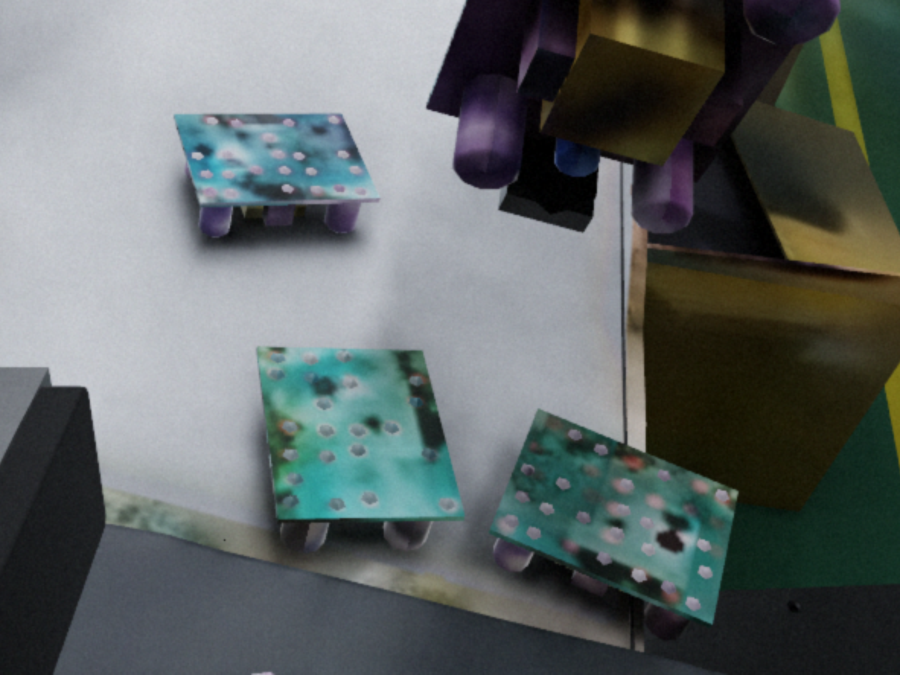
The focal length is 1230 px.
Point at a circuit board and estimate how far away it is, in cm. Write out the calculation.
Pixel: (660, 538)
Edge pixels: (507, 485), (721, 574)
Apparent span = √((721 - 507)² + (574 - 485)²) = 232 px
Real span ≈ 5.2 cm
Depth = focal length · real span / apparent span = 1230 · 5.2 / 232 = 27.6 cm
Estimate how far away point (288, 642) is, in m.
0.195
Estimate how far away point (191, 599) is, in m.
0.197
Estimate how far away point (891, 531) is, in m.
1.404
